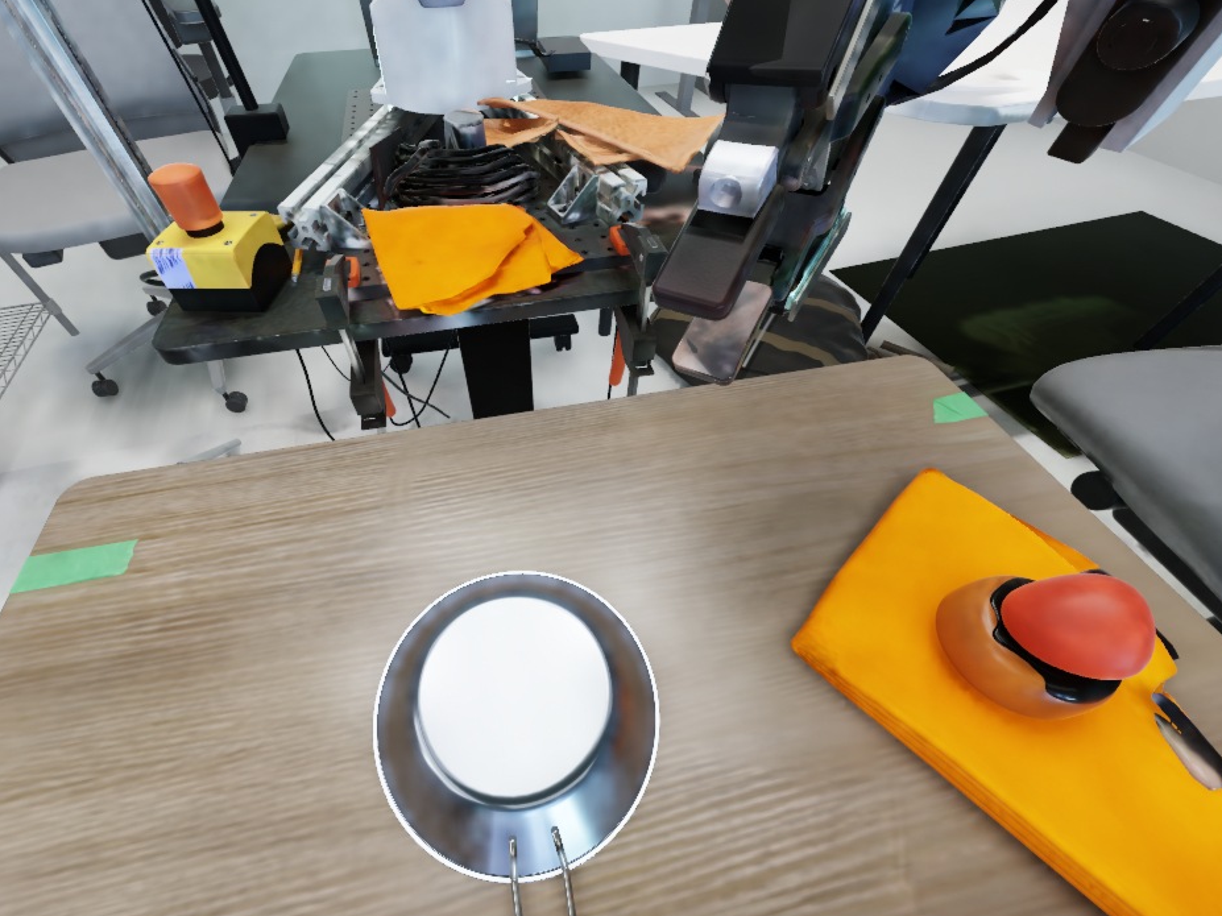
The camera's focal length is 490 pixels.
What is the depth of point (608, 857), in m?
0.20
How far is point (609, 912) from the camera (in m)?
0.19
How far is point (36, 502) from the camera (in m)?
1.18
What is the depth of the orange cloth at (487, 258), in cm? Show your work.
Real span ≈ 17.6 cm
Opposite edges: (378, 263), (578, 255)
Span in pixels = √((578 − 378)² + (263 − 255)²) = 200 px
Distance from the camera = focal length × real span / span in pixels = 490 × 17.6 / 200 = 43.1 cm
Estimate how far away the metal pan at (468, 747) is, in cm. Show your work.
Real span ≈ 11.9 cm
Opposite edges: (373, 738), (632, 813)
Span in pixels = √((632 − 373)² + (813 − 738)²) = 270 px
Distance from the camera = focal length × real span / span in pixels = 490 × 11.9 / 270 = 21.6 cm
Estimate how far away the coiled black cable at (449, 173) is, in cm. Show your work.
Real span ≈ 14.8 cm
Opposite edges: (391, 175), (536, 171)
Span in pixels = √((536 − 391)² + (175 − 171)²) = 145 px
Distance from the camera = focal length × real span / span in pixels = 490 × 14.8 / 145 = 50.0 cm
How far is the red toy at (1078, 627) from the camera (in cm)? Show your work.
Real span ≈ 3.9 cm
Opposite edges: (1078, 573), (1078, 674)
Span in pixels = 674 − 573 = 101 px
Distance from the camera = focal length × real span / span in pixels = 490 × 3.9 / 101 = 18.9 cm
